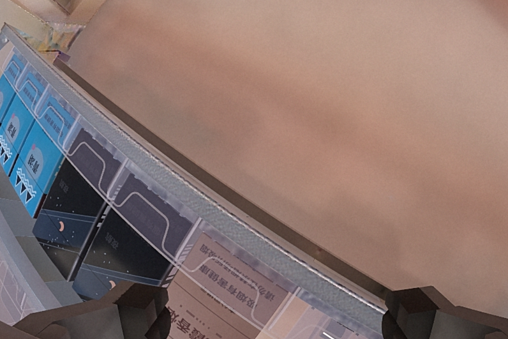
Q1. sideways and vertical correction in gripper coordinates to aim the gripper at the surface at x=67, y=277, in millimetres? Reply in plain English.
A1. It's 143 mm left and 39 mm down in the gripper's frame.

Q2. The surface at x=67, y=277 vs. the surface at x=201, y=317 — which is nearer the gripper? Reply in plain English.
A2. The surface at x=201, y=317 sits closer.

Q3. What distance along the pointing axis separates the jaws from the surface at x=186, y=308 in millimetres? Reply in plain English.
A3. The surface at x=186, y=308 is 59 mm ahead.

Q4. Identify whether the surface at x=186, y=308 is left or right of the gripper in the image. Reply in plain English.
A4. Left, as far as I can tell.

